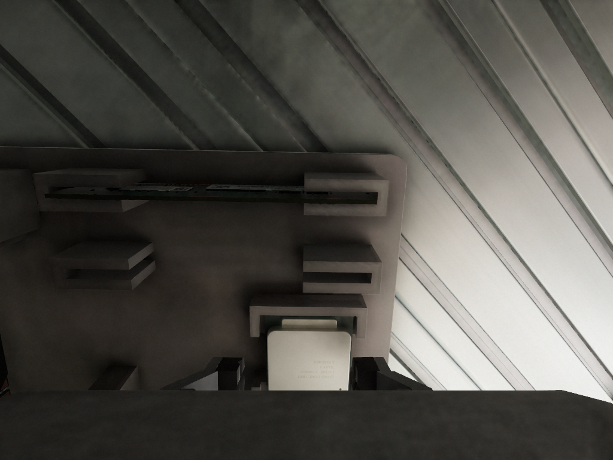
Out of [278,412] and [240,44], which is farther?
[240,44]

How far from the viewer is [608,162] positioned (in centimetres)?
16.8

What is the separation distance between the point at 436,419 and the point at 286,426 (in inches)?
1.66

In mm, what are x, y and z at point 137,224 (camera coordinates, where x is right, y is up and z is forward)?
(-84, 3, 169)

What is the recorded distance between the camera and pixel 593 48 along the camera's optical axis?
0.508ft

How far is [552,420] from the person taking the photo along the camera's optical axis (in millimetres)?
95

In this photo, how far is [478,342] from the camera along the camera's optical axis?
0.210 meters

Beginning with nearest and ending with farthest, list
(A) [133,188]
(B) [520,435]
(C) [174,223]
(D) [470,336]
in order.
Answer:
1. (B) [520,435]
2. (A) [133,188]
3. (C) [174,223]
4. (D) [470,336]

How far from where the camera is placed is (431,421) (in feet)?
0.309

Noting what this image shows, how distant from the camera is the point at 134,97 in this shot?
6.28 inches

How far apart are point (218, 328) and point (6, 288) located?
0.370 feet

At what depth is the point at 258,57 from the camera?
0.155 metres

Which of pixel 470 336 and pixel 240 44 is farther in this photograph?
pixel 470 336

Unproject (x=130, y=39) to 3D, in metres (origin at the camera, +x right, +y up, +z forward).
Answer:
(-0.080, 0.086, 0.153)

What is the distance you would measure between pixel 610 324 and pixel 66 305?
0.303 metres

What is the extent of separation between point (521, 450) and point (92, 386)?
190 millimetres

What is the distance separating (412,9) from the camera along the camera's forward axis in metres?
0.149

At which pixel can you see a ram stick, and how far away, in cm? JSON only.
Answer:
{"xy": [252, 194], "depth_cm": 14.3}
